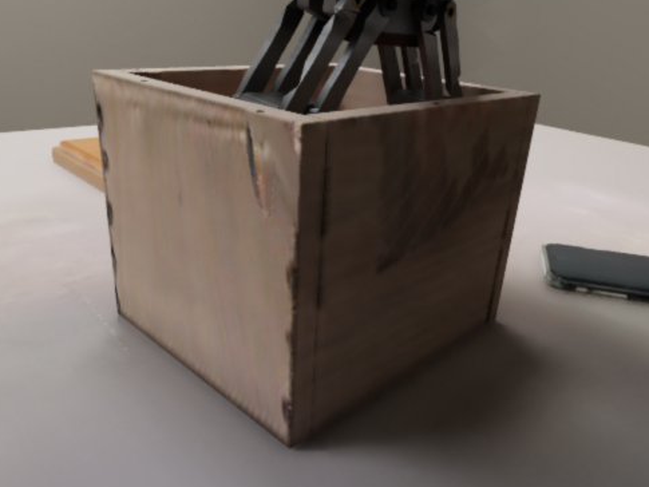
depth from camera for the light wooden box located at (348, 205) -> 21.1 cm
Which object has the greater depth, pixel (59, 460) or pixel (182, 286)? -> Pixel (182, 286)
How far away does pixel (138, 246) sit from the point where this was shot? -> 28.7 cm
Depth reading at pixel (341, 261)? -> 21.8 cm
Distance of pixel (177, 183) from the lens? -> 24.5 cm
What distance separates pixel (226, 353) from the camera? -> 25.0 cm
